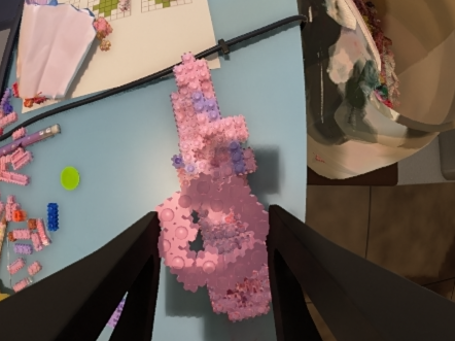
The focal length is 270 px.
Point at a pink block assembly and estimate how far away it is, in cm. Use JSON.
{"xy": [219, 203], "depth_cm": 8.6}
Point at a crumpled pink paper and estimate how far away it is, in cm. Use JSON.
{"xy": [48, 32], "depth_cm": 19.7}
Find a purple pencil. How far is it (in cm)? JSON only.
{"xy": [36, 138], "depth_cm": 20.1}
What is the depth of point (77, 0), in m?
0.215
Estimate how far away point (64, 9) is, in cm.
19.6
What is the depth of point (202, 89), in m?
0.171
